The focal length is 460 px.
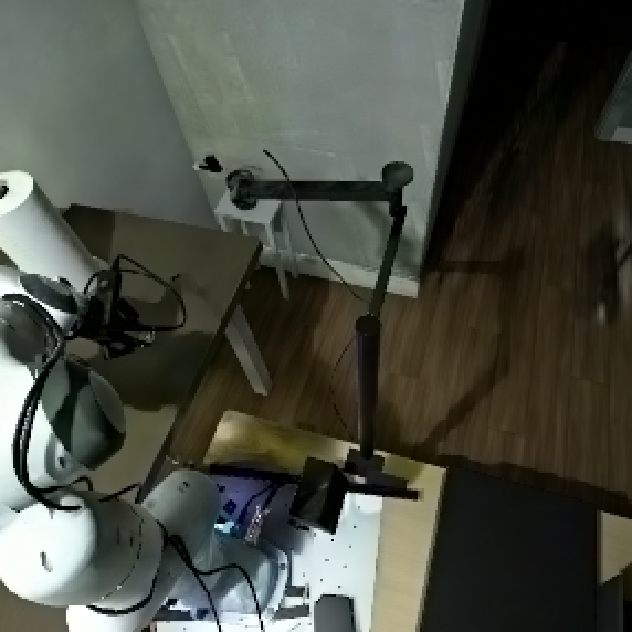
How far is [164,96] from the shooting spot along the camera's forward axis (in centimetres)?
168.4

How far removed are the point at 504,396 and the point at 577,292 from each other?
66.8cm

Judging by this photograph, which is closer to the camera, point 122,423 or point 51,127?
point 122,423

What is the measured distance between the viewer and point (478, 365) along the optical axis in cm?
197.4

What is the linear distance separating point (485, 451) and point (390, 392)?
1.442 feet

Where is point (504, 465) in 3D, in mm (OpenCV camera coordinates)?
(735, 582, 1739)

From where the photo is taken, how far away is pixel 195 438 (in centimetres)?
192.0

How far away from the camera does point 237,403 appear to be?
1.988 m

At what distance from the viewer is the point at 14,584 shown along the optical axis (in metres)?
0.407

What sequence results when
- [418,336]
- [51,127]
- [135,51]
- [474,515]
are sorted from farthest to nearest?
[418,336] → [135,51] → [51,127] → [474,515]

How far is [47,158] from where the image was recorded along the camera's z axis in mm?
1285

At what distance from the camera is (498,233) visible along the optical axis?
7.752 feet

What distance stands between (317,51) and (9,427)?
4.384ft

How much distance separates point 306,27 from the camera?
1339 mm

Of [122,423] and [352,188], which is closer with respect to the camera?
[122,423]

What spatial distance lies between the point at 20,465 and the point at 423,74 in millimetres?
1362

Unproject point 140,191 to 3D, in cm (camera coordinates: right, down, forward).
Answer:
(-60.4, -42.7, 166.8)
